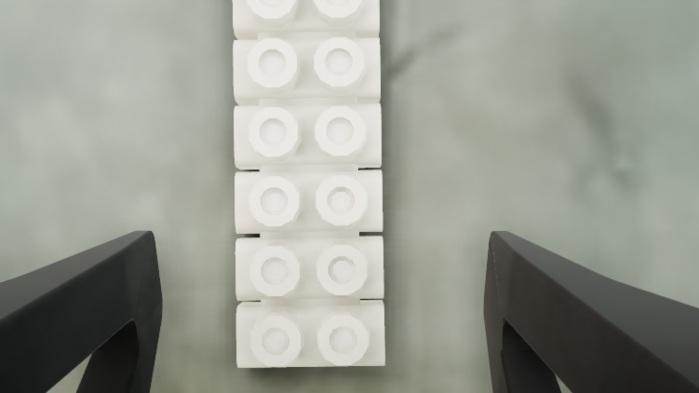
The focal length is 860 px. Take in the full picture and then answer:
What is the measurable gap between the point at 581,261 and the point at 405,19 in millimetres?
52

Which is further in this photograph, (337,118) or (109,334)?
(337,118)

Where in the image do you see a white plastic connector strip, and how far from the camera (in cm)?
(313, 123), 13.7 cm

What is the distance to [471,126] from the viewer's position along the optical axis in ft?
0.486

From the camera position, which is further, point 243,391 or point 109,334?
point 243,391

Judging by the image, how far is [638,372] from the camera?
6.6cm

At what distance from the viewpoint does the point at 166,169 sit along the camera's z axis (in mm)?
148

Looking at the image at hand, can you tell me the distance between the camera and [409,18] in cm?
14.9

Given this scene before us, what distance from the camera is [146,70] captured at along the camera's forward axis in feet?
0.487

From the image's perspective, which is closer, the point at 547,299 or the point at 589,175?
the point at 547,299

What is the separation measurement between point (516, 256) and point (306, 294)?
4.3cm

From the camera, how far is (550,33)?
0.149m

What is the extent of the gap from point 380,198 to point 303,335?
25 mm

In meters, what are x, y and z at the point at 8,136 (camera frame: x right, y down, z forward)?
(-0.059, -0.010, 0.148)

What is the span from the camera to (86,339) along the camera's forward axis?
0.094m

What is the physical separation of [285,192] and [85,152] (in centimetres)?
4.0

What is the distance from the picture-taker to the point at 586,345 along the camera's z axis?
78 mm

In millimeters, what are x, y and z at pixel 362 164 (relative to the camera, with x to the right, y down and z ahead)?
(2, -5, 139)
